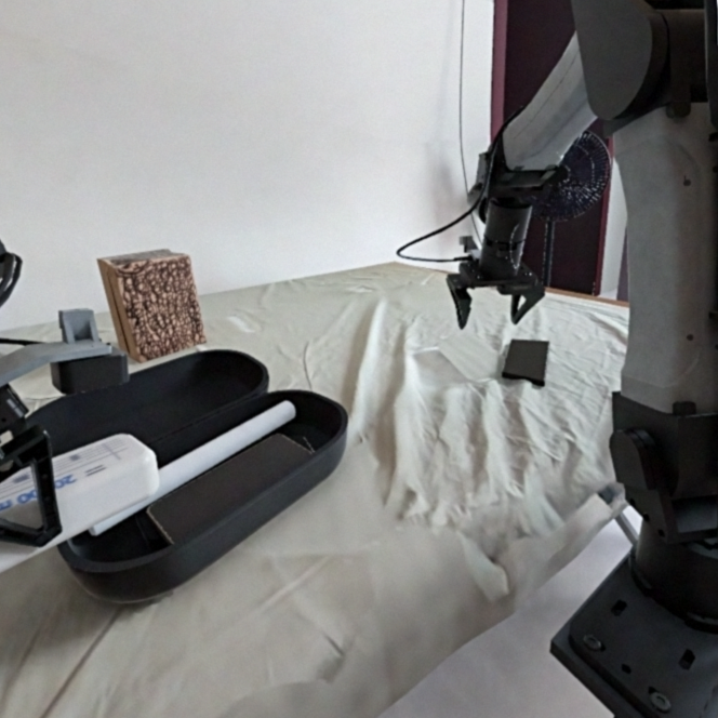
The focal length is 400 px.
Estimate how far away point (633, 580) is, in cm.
29.9
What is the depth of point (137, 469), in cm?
31.0
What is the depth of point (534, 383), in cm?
64.5
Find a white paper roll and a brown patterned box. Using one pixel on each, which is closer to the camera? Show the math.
White paper roll: at (191, 465), depth ≈ 43.4 cm
Brown patterned box: at (143, 283), depth ≈ 78.5 cm
Depths: 43.4 < 78.5
Closer to the camera: white paper roll
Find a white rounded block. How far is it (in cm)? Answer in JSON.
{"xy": [121, 467], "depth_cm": 30.3}
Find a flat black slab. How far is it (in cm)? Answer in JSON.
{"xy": [518, 355], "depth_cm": 73.5}
